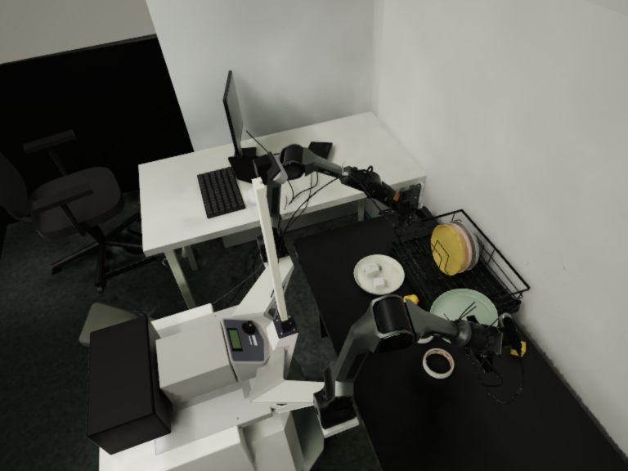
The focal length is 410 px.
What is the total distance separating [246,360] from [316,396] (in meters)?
0.274

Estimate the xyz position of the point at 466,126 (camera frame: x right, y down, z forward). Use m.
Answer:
(0.526, -0.376, 1.424)

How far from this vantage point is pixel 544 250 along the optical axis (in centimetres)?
122.3

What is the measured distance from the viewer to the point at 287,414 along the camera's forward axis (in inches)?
51.93

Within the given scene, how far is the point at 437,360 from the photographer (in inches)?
51.02

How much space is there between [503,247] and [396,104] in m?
0.838

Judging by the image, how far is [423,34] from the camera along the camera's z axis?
1522mm

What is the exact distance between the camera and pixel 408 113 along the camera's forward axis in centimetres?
179.9

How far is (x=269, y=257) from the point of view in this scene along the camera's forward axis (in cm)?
102.2

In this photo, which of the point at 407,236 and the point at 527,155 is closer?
the point at 527,155

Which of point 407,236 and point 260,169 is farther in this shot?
point 407,236

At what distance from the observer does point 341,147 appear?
1964 millimetres

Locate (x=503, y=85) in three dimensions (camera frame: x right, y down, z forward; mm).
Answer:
(551, -437, 1201)

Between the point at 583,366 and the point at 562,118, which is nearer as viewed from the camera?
the point at 562,118

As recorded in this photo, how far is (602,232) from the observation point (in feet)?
3.323

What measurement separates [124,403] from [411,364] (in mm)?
830

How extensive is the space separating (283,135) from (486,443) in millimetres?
1555
